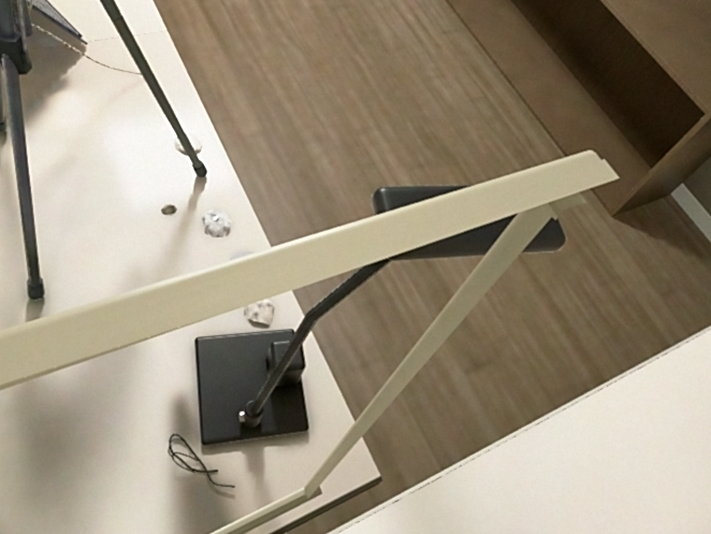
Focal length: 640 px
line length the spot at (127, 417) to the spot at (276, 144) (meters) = 1.32
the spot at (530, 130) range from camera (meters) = 2.26
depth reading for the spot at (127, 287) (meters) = 0.85
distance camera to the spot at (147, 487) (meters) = 0.74
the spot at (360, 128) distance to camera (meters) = 2.08
